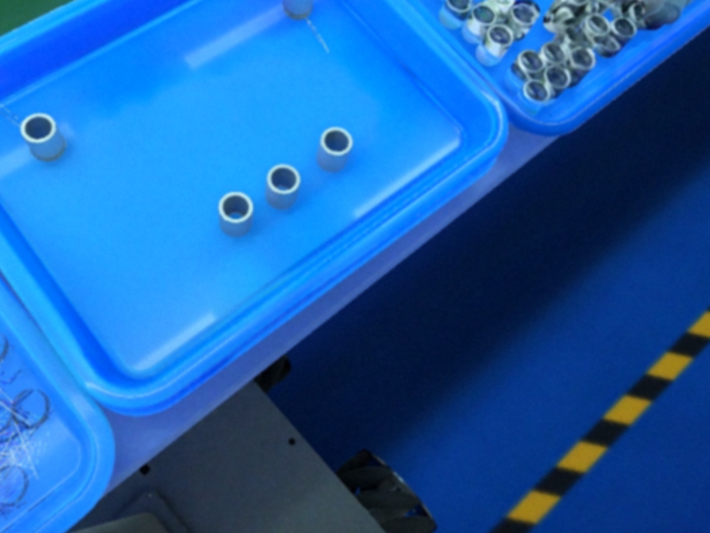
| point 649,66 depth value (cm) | 59.1 |
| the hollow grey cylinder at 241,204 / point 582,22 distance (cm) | 36.1 |
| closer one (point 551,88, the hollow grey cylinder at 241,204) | hollow grey cylinder at 241,204 |
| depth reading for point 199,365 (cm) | 40.3 |
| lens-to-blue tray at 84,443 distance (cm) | 40.7 |
